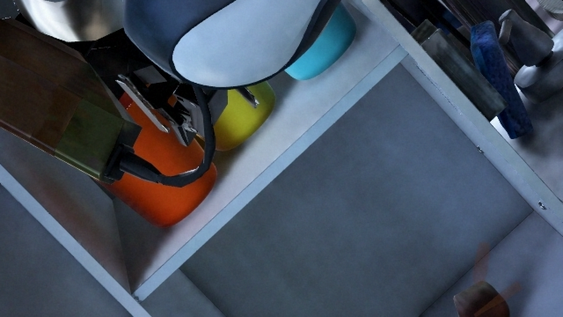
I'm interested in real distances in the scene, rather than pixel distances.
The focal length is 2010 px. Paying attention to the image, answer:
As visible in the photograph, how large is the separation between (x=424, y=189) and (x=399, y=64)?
10.4cm

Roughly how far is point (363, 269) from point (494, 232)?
0.11 meters

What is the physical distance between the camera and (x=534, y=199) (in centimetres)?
144.1

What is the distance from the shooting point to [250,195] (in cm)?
131.2

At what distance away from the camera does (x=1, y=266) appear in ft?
4.18

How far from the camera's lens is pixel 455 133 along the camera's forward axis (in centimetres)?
160.4

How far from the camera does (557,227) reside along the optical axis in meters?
1.50

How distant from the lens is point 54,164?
4.828 ft

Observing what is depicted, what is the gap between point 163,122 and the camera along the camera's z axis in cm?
134.5

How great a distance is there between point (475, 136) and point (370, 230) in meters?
0.18

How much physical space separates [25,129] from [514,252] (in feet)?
1.92

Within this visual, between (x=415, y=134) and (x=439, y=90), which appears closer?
(x=439, y=90)

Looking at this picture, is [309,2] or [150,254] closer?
[309,2]

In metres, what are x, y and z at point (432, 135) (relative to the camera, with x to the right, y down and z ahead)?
(0.120, -0.019, 1.602)

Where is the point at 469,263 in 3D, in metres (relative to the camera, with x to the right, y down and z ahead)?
(0.152, 0.085, 1.628)

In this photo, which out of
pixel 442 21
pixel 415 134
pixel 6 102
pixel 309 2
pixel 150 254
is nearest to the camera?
pixel 309 2

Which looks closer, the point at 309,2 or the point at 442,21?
the point at 309,2

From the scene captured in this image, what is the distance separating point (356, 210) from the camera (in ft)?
5.27

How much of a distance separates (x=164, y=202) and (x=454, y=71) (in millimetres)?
213

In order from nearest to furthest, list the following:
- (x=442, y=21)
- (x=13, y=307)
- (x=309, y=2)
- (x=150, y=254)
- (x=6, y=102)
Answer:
(x=309, y=2)
(x=6, y=102)
(x=13, y=307)
(x=150, y=254)
(x=442, y=21)

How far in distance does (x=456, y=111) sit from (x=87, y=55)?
0.35m

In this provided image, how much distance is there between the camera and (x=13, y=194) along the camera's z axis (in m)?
1.29

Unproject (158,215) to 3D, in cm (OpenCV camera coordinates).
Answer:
(-8.3, 3.8, 135.8)
